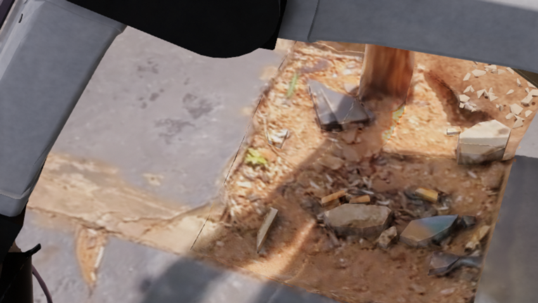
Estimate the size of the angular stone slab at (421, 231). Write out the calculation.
Real size: about 5.6 cm
Edges: (399, 236), (455, 226)
Size in pixels = sqrt((455 - 399)^2 + (236 - 226)^2) = 57 px
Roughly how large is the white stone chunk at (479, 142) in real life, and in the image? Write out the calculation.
Real size: about 4.9 cm
Edges: (457, 142), (508, 142)
Size in pixels = 508 - 457 = 51 px
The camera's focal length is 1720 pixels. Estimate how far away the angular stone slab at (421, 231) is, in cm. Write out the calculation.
Depth = focal length * real size / size in pixels = 1720 * 5.6 / 57 = 169.0 cm
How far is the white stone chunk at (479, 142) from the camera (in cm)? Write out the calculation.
Depth = focal length * real size / size in pixels = 1720 * 4.9 / 51 = 165.3 cm
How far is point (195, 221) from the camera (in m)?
1.568
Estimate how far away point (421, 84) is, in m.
1.746
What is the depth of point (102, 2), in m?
0.904
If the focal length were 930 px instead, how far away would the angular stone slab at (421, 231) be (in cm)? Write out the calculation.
Depth = focal length * real size / size in pixels = 930 * 5.6 / 57 = 91.4 cm
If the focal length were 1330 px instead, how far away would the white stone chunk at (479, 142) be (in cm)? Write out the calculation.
Depth = focal length * real size / size in pixels = 1330 * 4.9 / 51 = 127.8 cm
